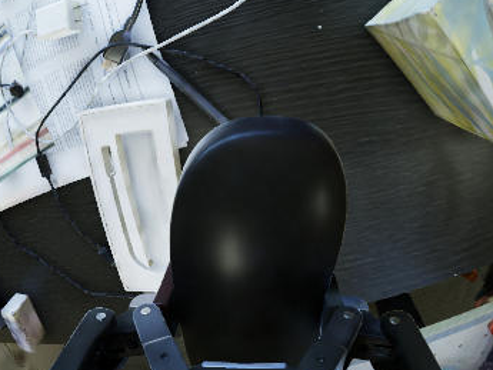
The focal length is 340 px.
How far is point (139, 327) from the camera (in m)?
0.117
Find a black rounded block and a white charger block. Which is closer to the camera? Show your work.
Black rounded block: at (233, 289), depth ≈ 13.4 cm
White charger block: at (47, 22), depth ≈ 23.4 cm
Comparison: 13.4 < 23.4
Closer to the camera: black rounded block
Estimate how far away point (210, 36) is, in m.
0.274
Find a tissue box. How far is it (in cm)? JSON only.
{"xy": [480, 65], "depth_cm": 15.6}
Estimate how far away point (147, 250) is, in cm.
35.0
